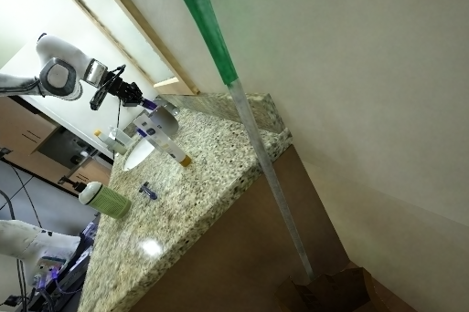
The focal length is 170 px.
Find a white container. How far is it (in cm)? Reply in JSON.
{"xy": [170, 146], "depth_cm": 41.3}
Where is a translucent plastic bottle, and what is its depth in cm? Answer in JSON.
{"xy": [128, 142], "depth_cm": 108.7}
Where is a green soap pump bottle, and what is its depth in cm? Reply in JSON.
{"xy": [89, 197], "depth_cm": 44.1}
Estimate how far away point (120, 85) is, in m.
0.645
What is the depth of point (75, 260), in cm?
66.3
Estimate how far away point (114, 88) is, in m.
0.636
